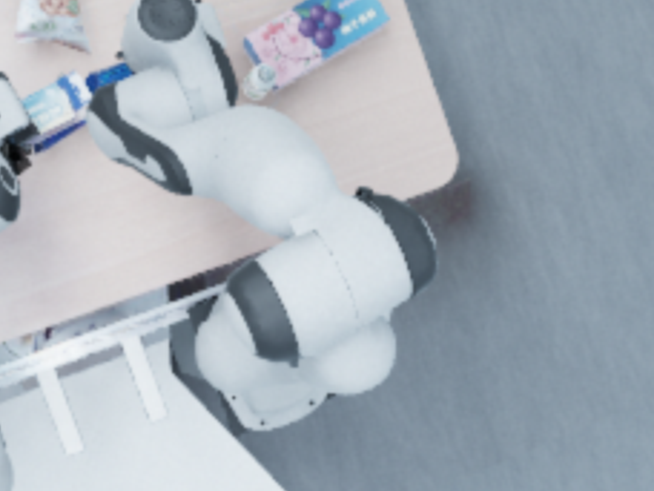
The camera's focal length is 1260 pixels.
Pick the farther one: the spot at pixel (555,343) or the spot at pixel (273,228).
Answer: The spot at pixel (555,343).
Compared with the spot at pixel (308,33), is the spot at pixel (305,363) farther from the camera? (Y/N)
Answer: N.
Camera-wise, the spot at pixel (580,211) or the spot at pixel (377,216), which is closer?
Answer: The spot at pixel (377,216).
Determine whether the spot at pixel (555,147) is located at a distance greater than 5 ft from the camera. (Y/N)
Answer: Y.
